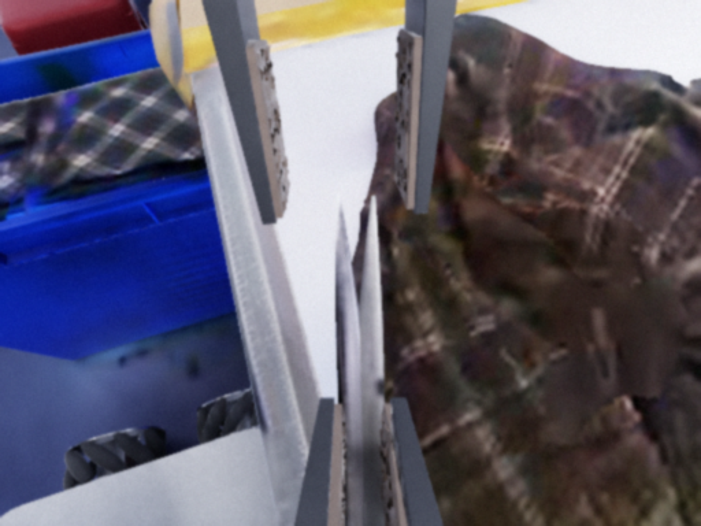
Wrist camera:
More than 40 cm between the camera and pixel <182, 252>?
Yes
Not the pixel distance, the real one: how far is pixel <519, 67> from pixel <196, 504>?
About 71.5 cm
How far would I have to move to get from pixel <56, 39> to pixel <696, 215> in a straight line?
About 132.3 cm
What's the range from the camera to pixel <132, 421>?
About 92.2 cm
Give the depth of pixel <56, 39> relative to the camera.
About 96.1 cm
